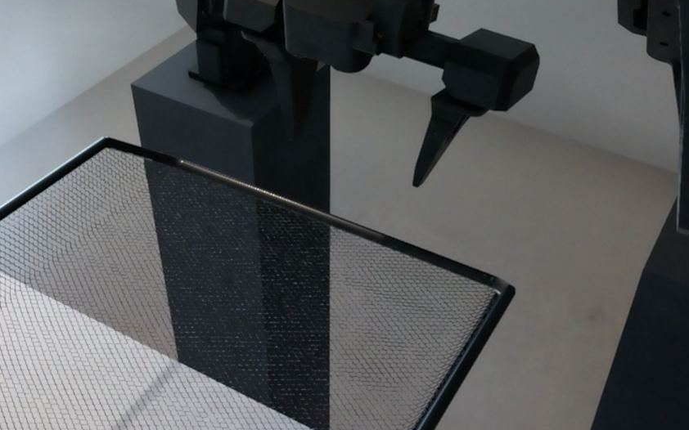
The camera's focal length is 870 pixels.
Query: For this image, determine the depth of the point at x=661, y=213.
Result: It's 6.2 feet away.
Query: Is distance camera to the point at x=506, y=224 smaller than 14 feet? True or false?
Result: True.
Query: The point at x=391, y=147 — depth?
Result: It's 6.8 feet away.
